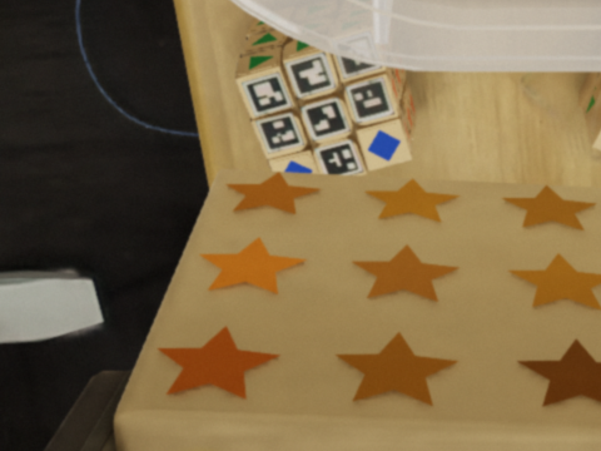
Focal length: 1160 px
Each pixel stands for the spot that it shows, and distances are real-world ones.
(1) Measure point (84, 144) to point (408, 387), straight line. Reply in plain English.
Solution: The distance separating point (84, 144) and point (408, 387) is roughly 50 inches.
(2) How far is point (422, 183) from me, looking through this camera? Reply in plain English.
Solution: From the lens, point (422, 183) is about 6 inches away.
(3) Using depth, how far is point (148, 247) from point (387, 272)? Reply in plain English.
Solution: Going straight from point (148, 247) to point (387, 272) covers 51 inches.
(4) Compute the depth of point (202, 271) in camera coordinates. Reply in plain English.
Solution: From the viewpoint of this photo, point (202, 271) is 5 inches away.
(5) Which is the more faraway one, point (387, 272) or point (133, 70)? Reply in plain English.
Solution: From the camera's viewpoint, the farther of point (387, 272) and point (133, 70) is point (133, 70).
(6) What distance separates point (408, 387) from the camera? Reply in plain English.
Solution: The estimated depth of point (408, 387) from the camera is 5 inches.
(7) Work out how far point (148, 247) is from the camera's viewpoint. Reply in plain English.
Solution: Point (148, 247) appears at a camera distance of 56 inches.
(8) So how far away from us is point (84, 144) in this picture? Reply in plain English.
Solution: The scene depth at point (84, 144) is 53 inches.
